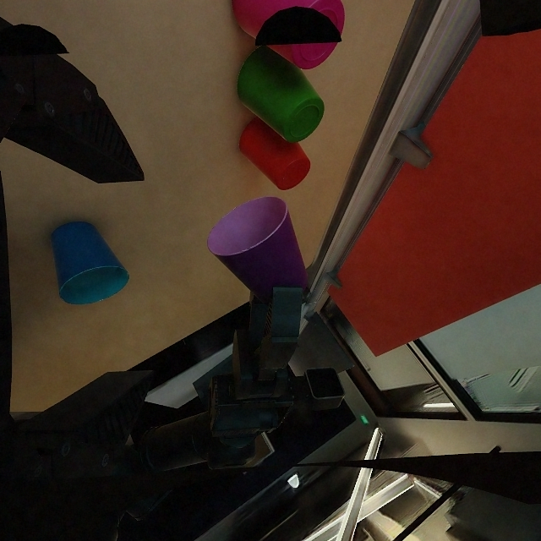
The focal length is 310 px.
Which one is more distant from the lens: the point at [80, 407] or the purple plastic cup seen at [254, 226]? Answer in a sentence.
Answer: When the point at [80, 407] and the purple plastic cup seen at [254, 226] are compared by camera distance, the farther is the purple plastic cup seen at [254, 226].
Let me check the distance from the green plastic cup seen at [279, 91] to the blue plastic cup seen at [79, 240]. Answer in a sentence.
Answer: Going straight from the green plastic cup seen at [279, 91] to the blue plastic cup seen at [79, 240] covers 0.282 m.
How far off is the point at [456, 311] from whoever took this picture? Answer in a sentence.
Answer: The distance between the lens and the point at [456, 311] is 0.671 m.
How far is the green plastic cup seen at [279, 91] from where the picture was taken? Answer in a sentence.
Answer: From the lens, the green plastic cup seen at [279, 91] is about 0.317 m away.
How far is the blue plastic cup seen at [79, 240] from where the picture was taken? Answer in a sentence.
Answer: The camera's distance to the blue plastic cup seen at [79, 240] comes out to 0.362 m.
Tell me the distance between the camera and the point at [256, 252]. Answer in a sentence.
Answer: The point at [256, 252] is at a depth of 0.236 m.
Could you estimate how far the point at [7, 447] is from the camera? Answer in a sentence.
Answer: The camera sees the point at [7, 447] at a depth of 0.083 m.
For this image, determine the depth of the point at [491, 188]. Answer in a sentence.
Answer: The range from the camera to the point at [491, 188] is 0.478 m.
